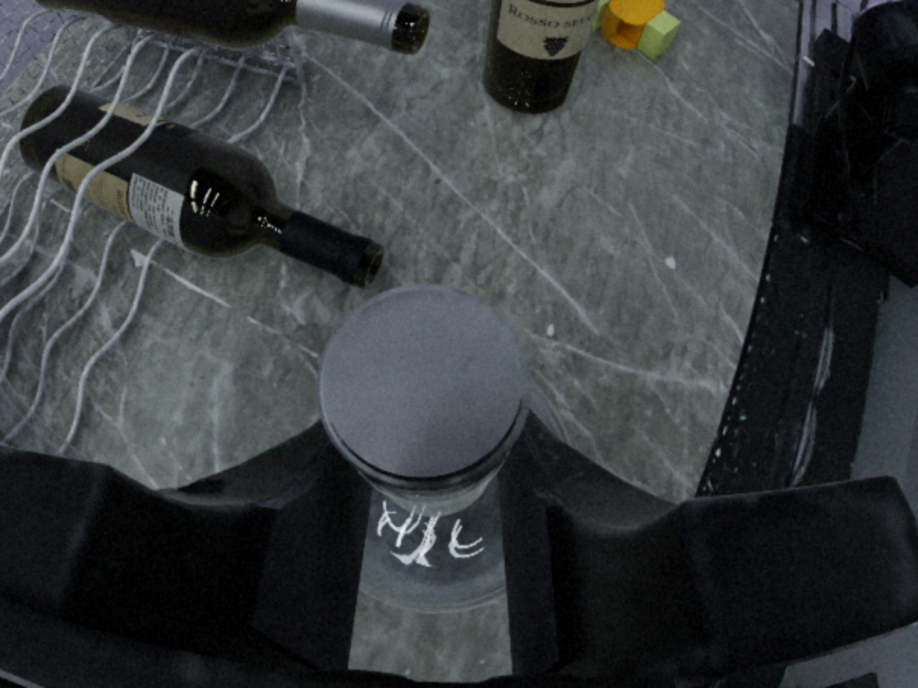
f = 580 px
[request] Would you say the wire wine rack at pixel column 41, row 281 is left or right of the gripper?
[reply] Left.
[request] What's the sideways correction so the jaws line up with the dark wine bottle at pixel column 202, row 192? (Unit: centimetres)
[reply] Left: 14.0 centimetres.
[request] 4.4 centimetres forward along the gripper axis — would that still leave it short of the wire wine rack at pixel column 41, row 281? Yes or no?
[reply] Yes.
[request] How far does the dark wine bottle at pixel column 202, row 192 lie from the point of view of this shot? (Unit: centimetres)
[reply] 31.7 centimetres.
